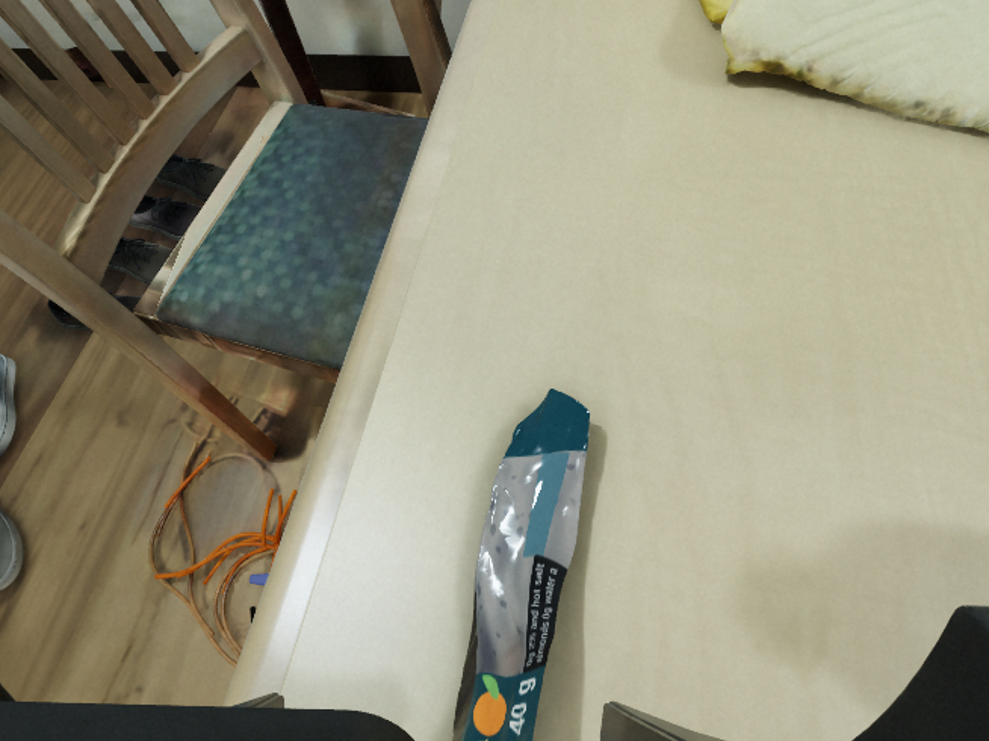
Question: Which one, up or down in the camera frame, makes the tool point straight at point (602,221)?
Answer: up

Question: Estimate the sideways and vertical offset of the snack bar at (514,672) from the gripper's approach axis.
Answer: right: 22 mm; down: 39 mm

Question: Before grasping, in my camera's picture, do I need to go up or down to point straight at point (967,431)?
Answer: up

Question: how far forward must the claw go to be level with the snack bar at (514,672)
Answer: 48 mm

